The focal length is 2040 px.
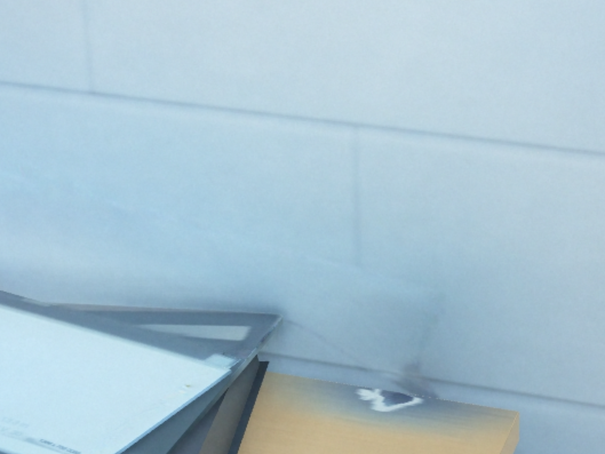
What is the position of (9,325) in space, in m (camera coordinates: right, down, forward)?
(-0.214, 0.072, 1.493)

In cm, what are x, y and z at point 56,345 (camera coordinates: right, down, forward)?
(-17.6, 8.5, 146.1)

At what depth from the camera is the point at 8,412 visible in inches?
54.08

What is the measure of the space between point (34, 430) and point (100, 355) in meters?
0.11

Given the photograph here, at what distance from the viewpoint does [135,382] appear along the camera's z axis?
140.9 centimetres

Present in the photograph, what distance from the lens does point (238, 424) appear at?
1.44m

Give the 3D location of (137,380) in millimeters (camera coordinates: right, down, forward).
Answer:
(-114, 106, 1412)

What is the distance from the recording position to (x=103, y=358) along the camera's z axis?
144.3 centimetres

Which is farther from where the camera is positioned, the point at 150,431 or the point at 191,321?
the point at 191,321

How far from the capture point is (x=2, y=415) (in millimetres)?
1369

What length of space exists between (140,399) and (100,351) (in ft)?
0.26

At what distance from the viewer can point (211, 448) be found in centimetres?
136.6

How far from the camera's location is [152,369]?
4.678ft

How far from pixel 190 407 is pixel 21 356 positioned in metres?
0.14

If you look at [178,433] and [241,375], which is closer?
[178,433]

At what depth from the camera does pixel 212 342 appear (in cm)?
146.8

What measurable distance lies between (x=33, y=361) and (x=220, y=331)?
0.14m

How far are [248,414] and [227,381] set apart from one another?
4.9 cm

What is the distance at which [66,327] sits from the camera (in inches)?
58.57

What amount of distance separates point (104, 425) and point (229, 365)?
0.12 meters

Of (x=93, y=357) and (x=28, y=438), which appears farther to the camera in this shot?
(x=93, y=357)
